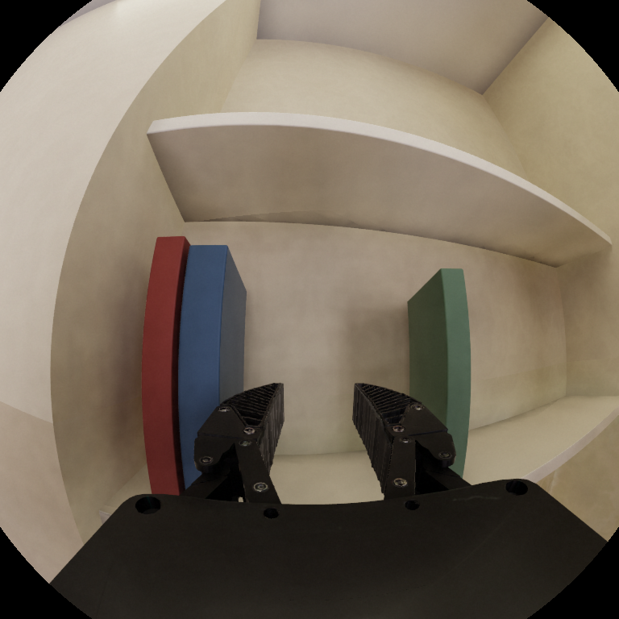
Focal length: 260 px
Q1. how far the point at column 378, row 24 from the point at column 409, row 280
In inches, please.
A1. 33.7 in

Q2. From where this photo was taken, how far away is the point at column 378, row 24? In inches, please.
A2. 17.4 in

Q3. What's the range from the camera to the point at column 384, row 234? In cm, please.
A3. 41.5 cm

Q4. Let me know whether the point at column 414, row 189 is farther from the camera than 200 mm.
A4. Yes

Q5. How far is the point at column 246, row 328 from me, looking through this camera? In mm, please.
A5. 357 mm

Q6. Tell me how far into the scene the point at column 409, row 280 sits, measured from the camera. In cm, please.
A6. 40.5 cm

